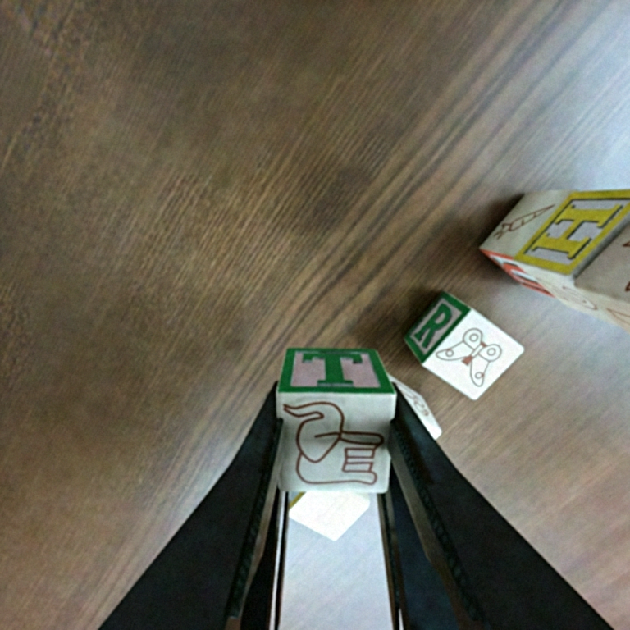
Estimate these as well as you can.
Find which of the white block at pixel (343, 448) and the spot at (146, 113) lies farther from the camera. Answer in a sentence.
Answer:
Of the two, the white block at pixel (343, 448) and the spot at (146, 113), the farther is the spot at (146, 113).
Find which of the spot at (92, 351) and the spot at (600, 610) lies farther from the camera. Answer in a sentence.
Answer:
Of the two, the spot at (92, 351) and the spot at (600, 610), the farther is the spot at (600, 610).
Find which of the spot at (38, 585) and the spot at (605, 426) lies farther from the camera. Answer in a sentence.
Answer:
Of the two, the spot at (38, 585) and the spot at (605, 426), the farther is the spot at (38, 585).
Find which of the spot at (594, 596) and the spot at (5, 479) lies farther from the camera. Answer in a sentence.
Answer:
Of the two, the spot at (594, 596) and the spot at (5, 479), the farther is the spot at (594, 596).
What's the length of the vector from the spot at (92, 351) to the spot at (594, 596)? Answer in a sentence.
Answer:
The distance of the spot at (92, 351) from the spot at (594, 596) is about 35.1 cm.
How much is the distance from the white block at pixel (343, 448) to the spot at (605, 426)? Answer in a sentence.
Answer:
The distance separating the white block at pixel (343, 448) and the spot at (605, 426) is roughly 18.3 cm.
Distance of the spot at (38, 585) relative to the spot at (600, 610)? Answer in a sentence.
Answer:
Taking depth into account, the spot at (600, 610) and the spot at (38, 585) are 37.9 cm apart.
